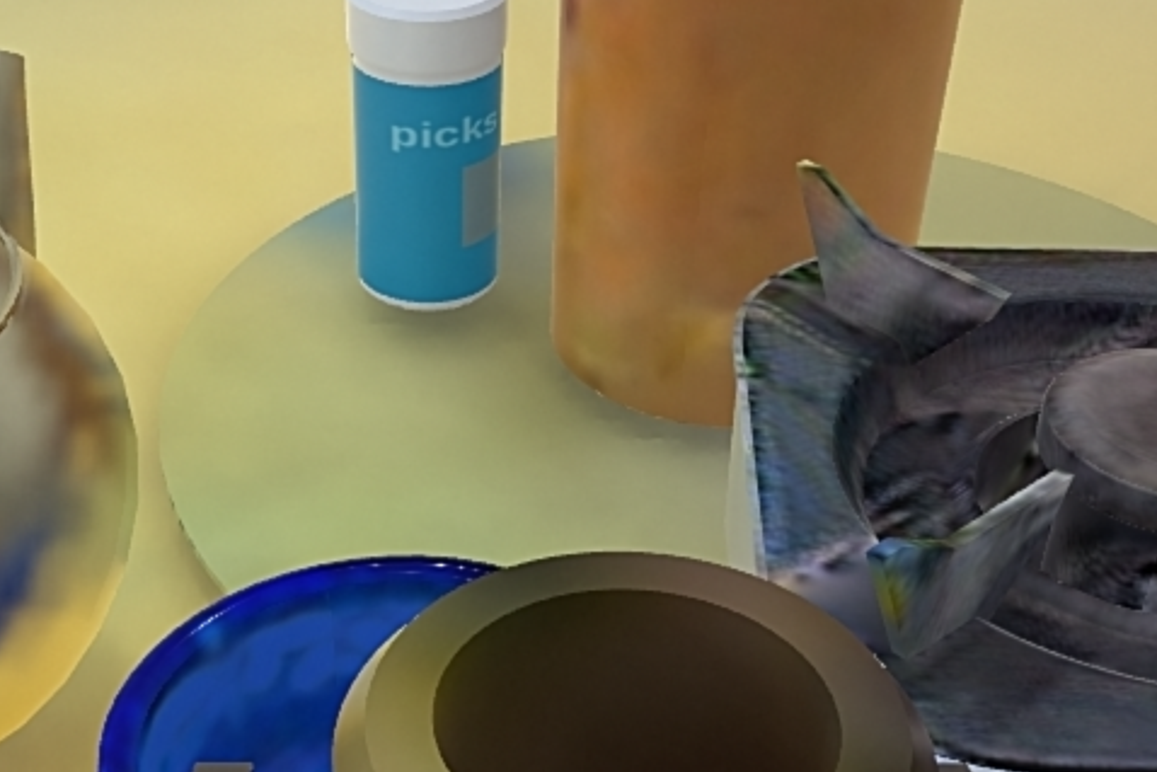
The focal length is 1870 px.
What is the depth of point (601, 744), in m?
0.096
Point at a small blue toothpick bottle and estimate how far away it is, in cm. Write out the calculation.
Location: (444, 114)
Endpoints: (353, 133), (501, 133)
Span in the image = 501 − 353 = 148 px
Actual span ≈ 4.1 cm
Distance = focal length × actual span / span in the image = 1870 × 4.1 / 148 = 51.8 cm
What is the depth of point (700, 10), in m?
0.426
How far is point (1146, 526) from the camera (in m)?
0.332
